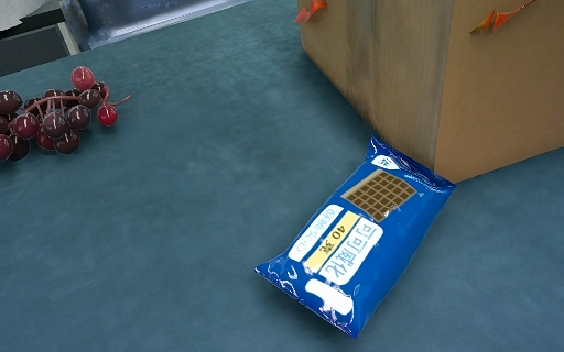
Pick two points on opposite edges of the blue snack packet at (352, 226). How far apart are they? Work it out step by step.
Real size ≈ 5.3 cm
Opposite edges: (322, 205), (407, 265)
Apparent size = sqrt((407 - 322)^2 + (265 - 205)^2) = 104 px
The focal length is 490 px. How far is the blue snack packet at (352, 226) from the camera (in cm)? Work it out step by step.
Distance = focal length * real size / apparent size = 490 * 5.3 / 104 = 25.0 cm
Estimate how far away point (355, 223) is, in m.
0.250
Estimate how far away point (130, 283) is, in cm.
27.8
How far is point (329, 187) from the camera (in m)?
0.318
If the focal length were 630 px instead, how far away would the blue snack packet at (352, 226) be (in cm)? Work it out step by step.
Distance = focal length * real size / apparent size = 630 * 5.3 / 104 = 32.1 cm
